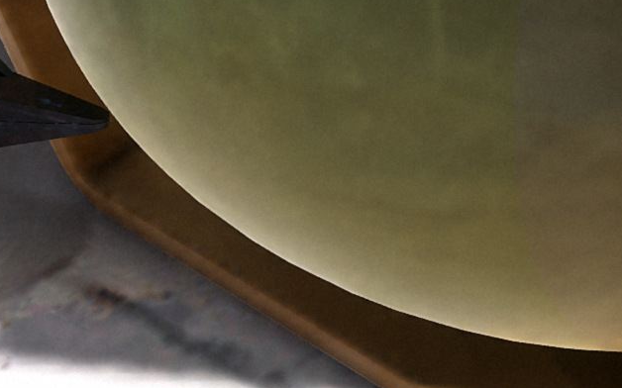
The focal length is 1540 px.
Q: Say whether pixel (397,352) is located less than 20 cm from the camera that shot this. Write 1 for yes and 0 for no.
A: 0
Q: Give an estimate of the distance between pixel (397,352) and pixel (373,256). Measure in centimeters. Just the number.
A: 12
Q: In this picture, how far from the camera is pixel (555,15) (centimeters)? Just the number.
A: 31
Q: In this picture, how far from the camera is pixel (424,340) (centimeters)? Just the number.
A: 49
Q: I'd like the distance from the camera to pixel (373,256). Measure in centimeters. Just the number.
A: 38
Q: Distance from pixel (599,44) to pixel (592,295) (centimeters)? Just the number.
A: 7
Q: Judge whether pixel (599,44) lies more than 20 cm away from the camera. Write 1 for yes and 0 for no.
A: 1
